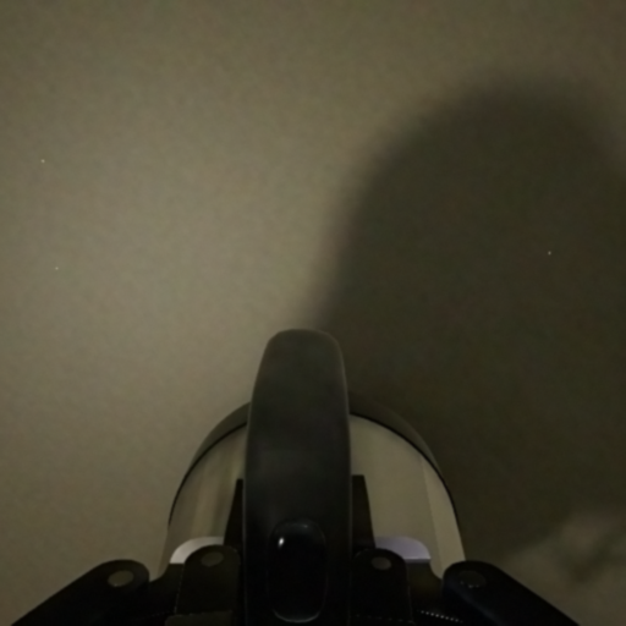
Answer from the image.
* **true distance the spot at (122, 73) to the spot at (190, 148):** 5 cm
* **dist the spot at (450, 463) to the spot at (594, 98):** 21 cm
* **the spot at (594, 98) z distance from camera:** 31 cm
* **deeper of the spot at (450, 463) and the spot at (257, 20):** the spot at (450, 463)
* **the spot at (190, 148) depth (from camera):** 32 cm
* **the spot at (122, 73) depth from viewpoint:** 31 cm
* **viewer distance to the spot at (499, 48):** 30 cm
